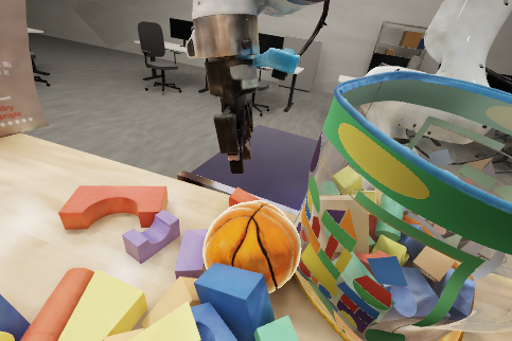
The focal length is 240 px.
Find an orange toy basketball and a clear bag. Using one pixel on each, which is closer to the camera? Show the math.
Orange toy basketball: pixel (275, 244), depth ≈ 30.6 cm
Clear bag: pixel (424, 187), depth ≈ 17.9 cm
Compare the depths: 17.9 < 30.6
Closer: clear bag
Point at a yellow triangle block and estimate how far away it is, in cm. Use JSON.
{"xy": [91, 322], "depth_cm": 26.0}
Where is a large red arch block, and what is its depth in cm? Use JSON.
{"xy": [78, 211], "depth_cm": 39.0}
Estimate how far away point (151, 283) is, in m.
0.344
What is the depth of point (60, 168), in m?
0.536
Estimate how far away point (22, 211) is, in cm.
42.2
